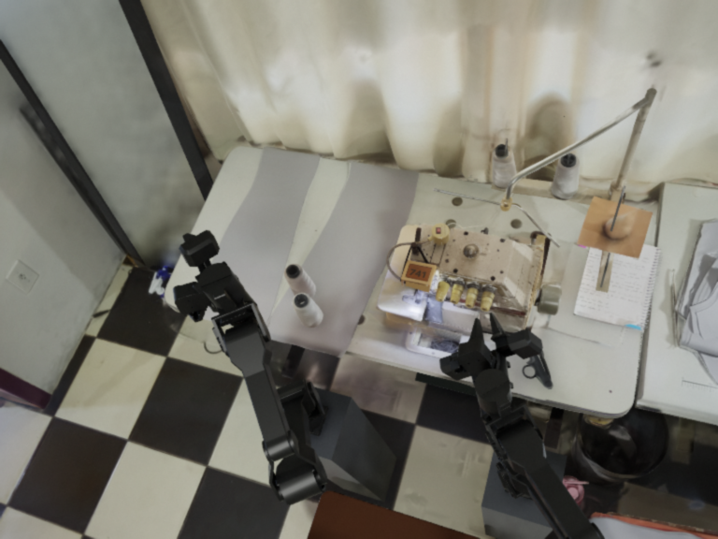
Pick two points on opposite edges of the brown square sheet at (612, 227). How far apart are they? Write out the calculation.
True size: about 12.1 cm
Endpoints: (584, 219), (645, 236)
Size in pixels = sqrt((645 - 584)^2 + (236 - 219)^2) = 63 px
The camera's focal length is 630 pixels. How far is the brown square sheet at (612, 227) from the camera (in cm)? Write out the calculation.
Depth = focal length * true size / size in pixels = 630 * 12.1 / 63 = 121.0 cm
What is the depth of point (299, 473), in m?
1.023
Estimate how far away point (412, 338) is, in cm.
142.2
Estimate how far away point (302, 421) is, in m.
1.169
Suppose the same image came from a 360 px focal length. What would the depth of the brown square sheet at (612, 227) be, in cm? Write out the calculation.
Depth = focal length * true size / size in pixels = 360 * 12.1 / 63 = 69.1 cm
